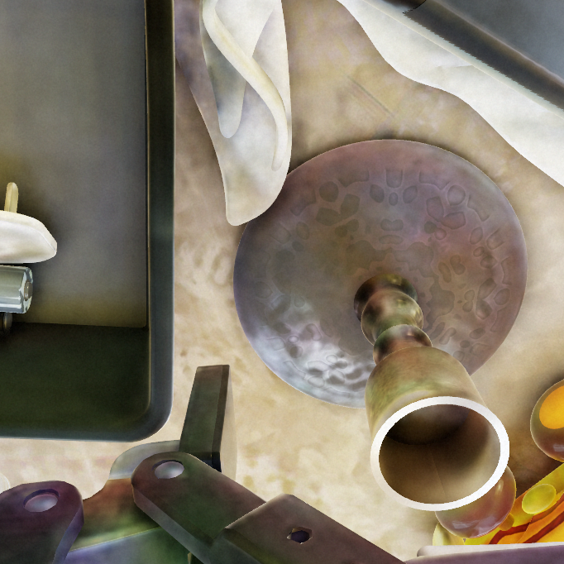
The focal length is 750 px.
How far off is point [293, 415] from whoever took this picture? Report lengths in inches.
10.5 in
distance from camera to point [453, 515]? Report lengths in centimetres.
25.4 cm
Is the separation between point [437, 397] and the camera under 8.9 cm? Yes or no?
no
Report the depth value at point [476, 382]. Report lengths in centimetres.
26.2 cm
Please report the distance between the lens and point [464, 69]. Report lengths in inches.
7.9 in
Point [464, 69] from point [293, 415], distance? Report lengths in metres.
0.130 m
